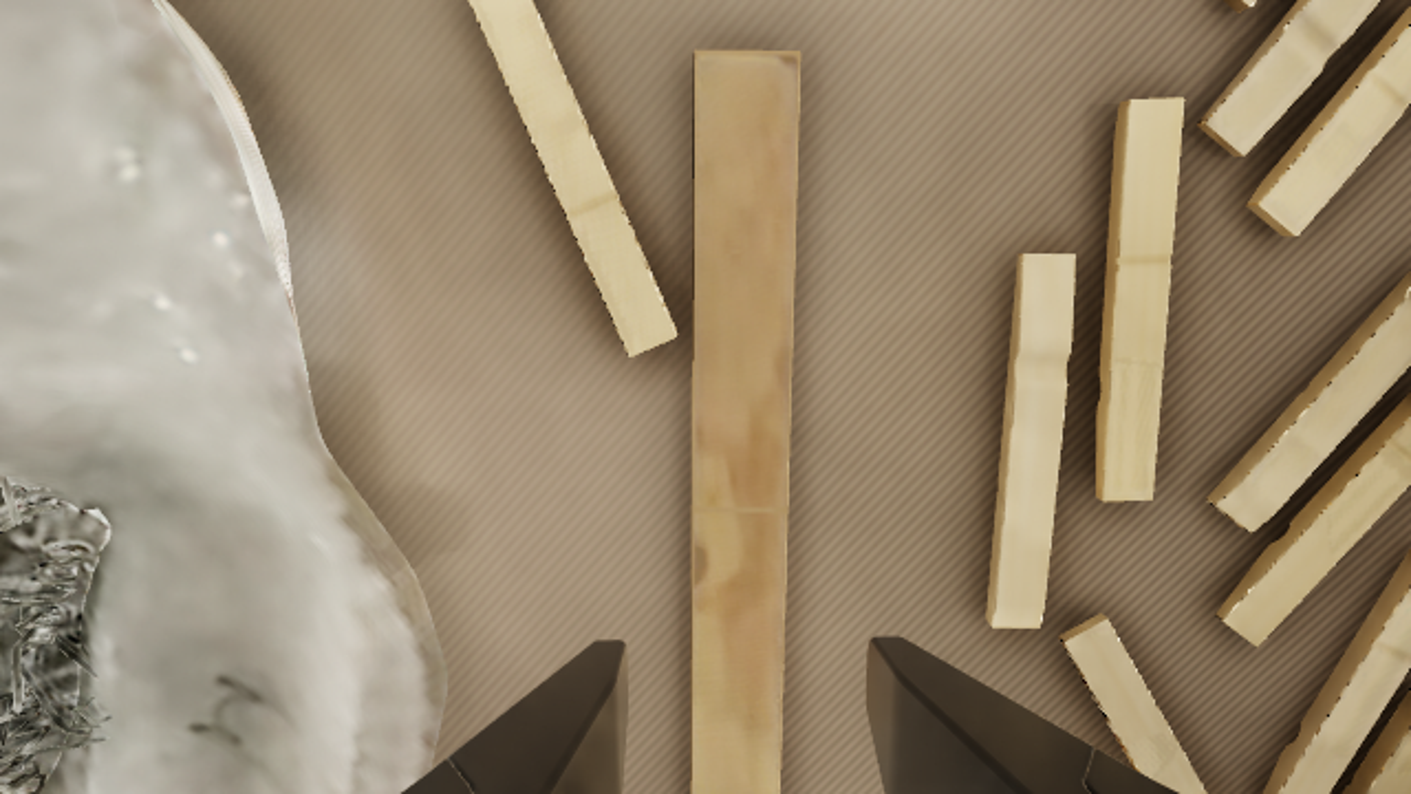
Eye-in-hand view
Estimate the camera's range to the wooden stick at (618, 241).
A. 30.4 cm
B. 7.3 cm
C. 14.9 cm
C
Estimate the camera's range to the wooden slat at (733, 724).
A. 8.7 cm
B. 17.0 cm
B
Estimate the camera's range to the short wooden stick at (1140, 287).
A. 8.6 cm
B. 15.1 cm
B
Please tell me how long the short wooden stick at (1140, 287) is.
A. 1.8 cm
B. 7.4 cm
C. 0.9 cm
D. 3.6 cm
B
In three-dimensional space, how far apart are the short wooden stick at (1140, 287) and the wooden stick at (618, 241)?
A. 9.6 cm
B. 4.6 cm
A
